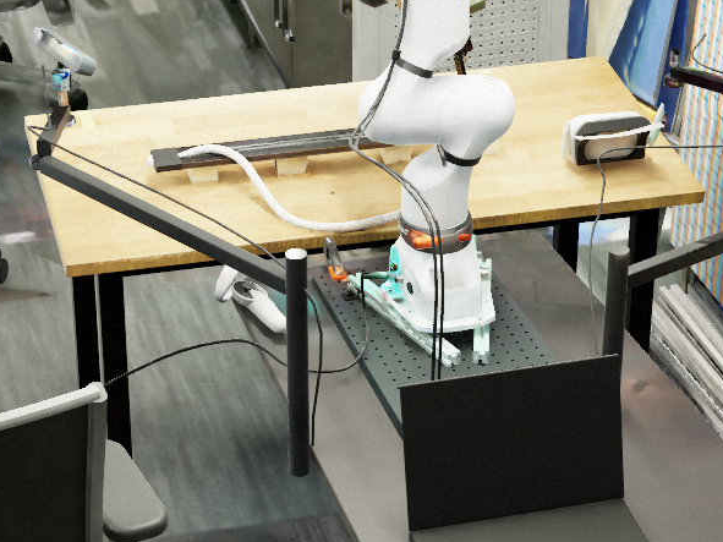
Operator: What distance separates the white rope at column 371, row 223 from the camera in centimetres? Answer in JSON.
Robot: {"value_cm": 448}
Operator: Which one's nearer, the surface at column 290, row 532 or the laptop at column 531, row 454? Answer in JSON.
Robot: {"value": "laptop at column 531, row 454"}
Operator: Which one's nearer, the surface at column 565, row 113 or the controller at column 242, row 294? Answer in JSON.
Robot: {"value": "controller at column 242, row 294"}
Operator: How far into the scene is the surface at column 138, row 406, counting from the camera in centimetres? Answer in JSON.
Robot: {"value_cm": 529}
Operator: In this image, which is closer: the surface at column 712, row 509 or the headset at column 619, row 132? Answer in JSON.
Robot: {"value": "surface at column 712, row 509"}
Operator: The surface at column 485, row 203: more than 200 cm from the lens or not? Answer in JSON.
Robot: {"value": true}
